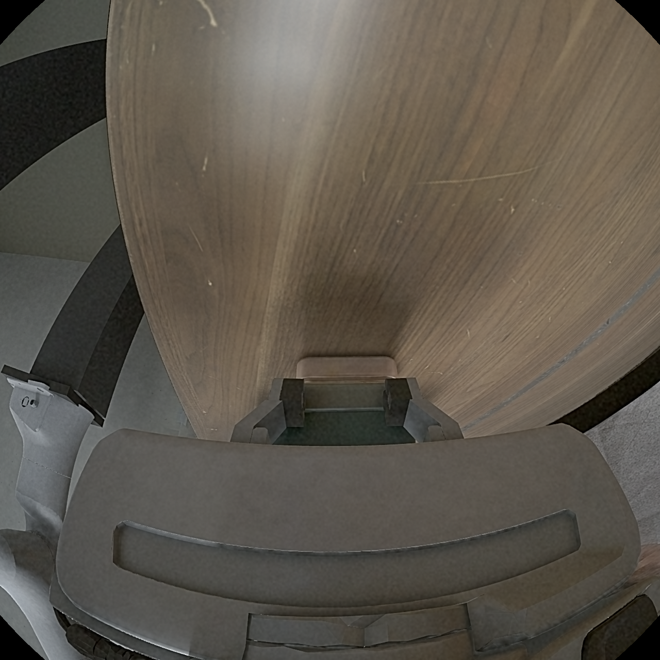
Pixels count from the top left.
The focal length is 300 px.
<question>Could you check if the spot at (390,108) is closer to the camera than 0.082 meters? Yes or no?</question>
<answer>no</answer>
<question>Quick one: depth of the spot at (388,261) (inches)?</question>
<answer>Estimated at 7.5 inches.</answer>
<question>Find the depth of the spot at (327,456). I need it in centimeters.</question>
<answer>9.1 centimeters.</answer>
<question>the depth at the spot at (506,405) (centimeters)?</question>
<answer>Close to 40.4 centimeters.</answer>
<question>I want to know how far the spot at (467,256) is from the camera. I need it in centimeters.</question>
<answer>It's 18.4 centimeters away.</answer>
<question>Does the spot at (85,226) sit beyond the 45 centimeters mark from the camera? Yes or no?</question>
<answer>yes</answer>
